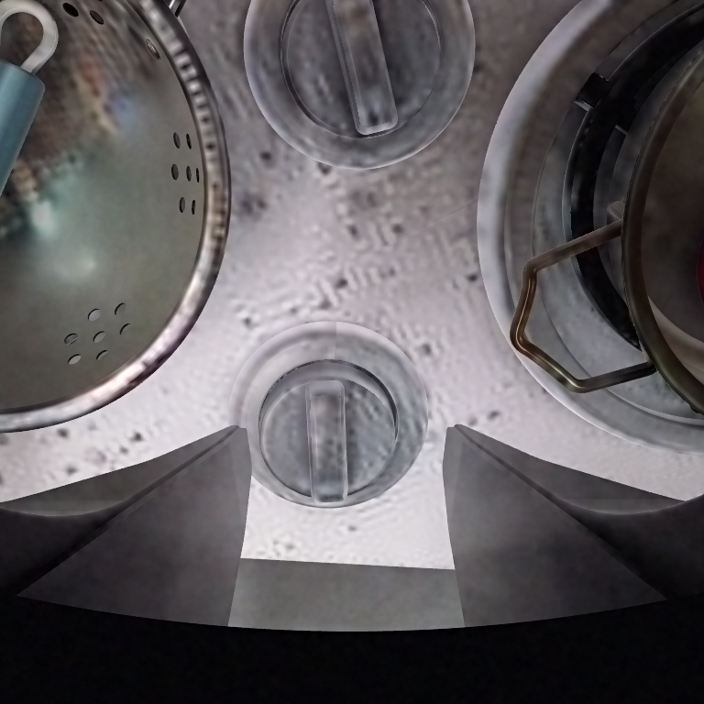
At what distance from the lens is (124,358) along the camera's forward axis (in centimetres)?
15.6

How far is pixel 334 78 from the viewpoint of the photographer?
0.589ft

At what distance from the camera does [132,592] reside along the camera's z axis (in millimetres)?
72

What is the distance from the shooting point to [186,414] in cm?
21.8

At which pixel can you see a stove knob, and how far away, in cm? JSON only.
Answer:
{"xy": [342, 428], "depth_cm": 19.8}

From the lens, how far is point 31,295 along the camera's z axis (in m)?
0.175

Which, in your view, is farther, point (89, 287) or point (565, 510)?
point (89, 287)

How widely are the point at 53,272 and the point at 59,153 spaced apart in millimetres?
26

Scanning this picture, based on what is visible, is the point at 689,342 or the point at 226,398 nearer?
the point at 689,342

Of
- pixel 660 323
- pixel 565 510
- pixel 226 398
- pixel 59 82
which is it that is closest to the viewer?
pixel 565 510

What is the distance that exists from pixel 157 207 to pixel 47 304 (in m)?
0.034

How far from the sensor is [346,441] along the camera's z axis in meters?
0.207

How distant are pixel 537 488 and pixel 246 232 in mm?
138

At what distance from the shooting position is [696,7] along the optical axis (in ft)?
0.568

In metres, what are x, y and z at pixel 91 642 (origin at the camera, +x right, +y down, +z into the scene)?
(-0.006, 0.006, 0.017)

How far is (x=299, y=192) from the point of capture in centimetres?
19.9

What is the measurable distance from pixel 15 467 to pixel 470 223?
14.2 centimetres

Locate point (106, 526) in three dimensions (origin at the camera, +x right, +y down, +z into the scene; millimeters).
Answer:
(-20, 15, 66)
